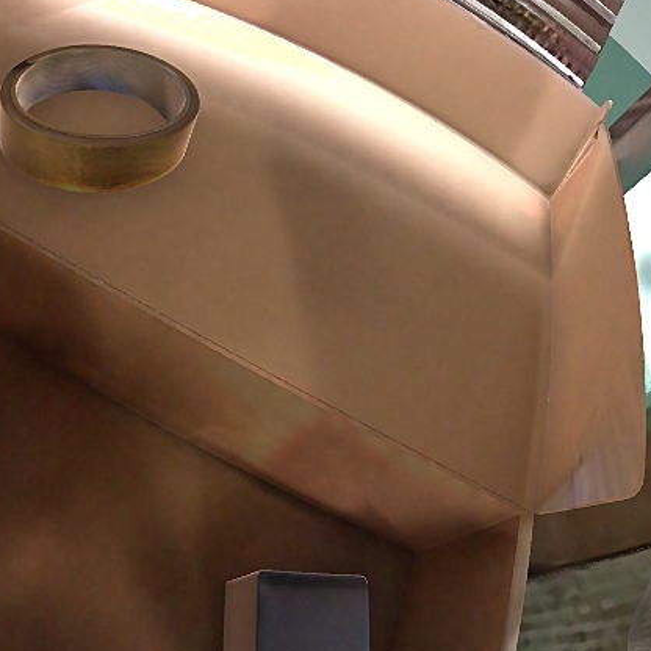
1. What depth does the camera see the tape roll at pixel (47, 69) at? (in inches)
6.8 inches.
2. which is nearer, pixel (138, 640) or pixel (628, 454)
Pixel (628, 454).
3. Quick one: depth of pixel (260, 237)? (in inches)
7.6 inches.
